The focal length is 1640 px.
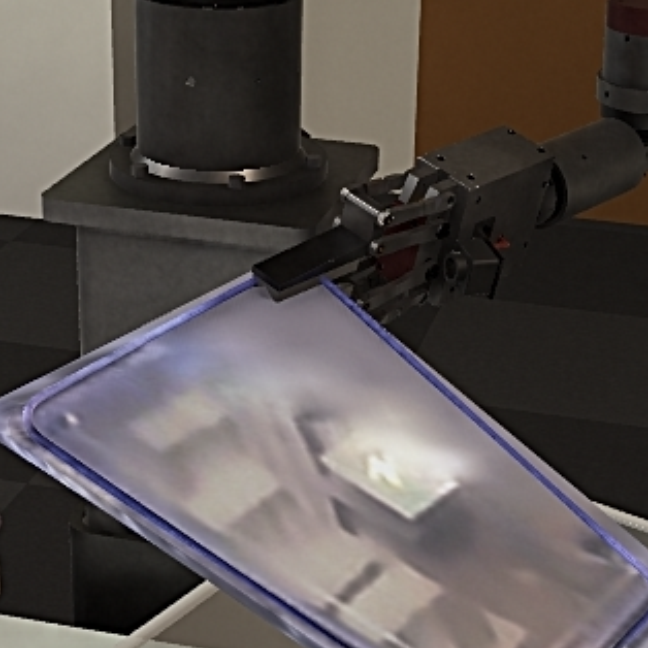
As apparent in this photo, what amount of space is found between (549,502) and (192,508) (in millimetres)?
165

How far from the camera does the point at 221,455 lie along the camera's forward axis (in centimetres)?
72.9

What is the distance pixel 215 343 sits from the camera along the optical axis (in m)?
0.797

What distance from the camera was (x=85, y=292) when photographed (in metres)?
1.000

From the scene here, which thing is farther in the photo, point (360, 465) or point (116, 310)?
point (116, 310)

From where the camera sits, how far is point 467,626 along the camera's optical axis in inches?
26.35

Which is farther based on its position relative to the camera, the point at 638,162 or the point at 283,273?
the point at 638,162

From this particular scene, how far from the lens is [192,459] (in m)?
0.723

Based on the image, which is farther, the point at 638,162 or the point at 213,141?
the point at 638,162

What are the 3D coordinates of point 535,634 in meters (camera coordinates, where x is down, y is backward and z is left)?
(0.127, -0.673, -0.087)

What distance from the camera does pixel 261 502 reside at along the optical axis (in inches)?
27.87

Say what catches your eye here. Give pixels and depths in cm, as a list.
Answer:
- lid (459, 564): 69.9 cm

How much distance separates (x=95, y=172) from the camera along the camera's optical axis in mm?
1012

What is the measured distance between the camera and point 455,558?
2.302ft

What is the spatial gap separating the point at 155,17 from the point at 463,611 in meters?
0.429

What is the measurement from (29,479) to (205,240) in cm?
183.6

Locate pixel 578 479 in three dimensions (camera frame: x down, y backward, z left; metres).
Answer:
(0.261, -2.740, -0.427)

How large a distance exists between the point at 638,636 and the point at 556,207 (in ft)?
1.212
